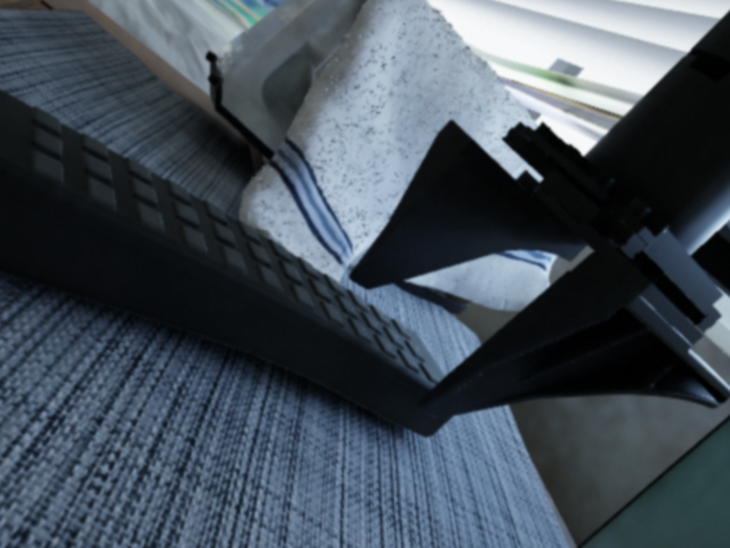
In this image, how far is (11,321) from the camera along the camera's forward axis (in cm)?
16.5

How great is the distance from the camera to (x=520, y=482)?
32.0cm

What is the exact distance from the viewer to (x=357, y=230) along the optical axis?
368 mm

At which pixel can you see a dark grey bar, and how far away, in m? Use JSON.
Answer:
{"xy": [22, 159], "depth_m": 0.164}

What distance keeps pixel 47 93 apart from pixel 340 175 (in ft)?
0.468

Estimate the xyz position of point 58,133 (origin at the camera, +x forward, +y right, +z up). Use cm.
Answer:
(18.8, -8.3, 3.8)

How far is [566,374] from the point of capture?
24.8 centimetres

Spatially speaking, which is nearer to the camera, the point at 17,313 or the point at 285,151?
the point at 17,313

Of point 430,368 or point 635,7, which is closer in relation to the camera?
point 430,368

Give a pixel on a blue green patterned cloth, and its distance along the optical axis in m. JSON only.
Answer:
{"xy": [241, 8], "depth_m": 1.140}

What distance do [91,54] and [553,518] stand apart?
12.76 inches

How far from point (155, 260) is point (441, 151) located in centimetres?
14.4

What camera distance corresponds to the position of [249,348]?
21.4 centimetres

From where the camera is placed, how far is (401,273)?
30.3cm

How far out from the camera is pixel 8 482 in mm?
130

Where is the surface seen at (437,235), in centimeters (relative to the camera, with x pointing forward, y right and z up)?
(29.9, 3.2, 1.7)

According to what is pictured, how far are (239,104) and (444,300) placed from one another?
7.79 inches

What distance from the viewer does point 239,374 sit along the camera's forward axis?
0.221 metres

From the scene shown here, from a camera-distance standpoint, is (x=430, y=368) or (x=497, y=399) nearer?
(x=497, y=399)
